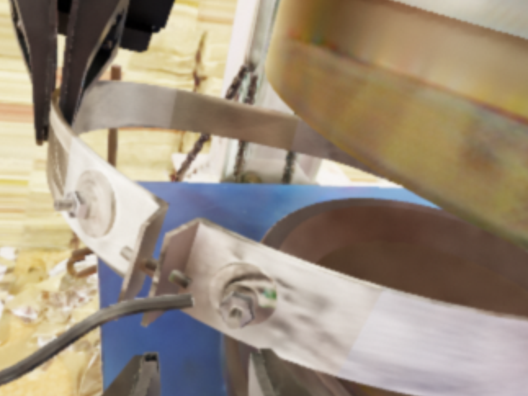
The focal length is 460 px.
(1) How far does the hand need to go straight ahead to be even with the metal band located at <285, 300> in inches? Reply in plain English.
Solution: In the gripper's forward direction, the gap from the tips to the metal band located at <285, 300> measures 1.2 in.
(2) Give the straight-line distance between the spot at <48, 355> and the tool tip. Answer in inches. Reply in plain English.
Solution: Measured at the fingertips, my distance to the spot at <48, 355> is 1.5 in.
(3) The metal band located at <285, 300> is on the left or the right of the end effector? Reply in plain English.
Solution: From the hand's current position, the metal band located at <285, 300> is to the right.
